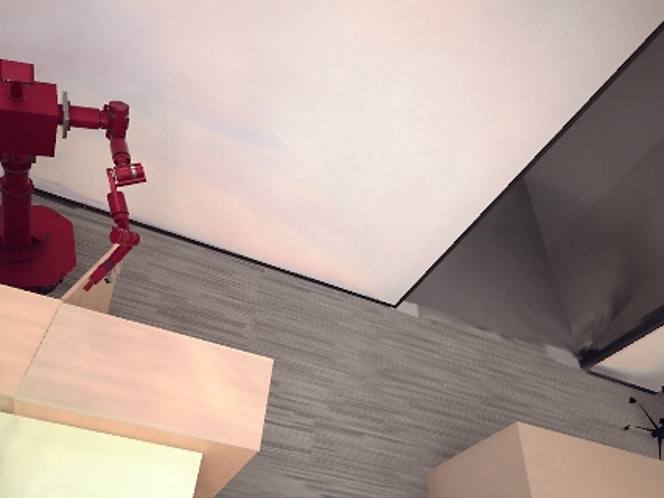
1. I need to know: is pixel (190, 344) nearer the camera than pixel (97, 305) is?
yes
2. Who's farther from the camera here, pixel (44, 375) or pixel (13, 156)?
pixel (13, 156)
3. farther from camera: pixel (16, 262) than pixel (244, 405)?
yes
